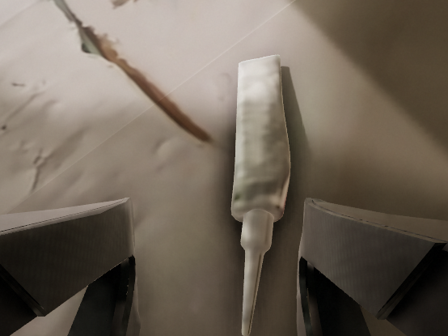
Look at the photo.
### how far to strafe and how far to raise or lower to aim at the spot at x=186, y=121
0.9 cm left and 0.5 cm up, then it's aligned.

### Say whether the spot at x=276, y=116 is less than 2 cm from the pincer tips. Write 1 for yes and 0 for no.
0

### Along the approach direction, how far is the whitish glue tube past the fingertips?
Approx. 3.3 cm.

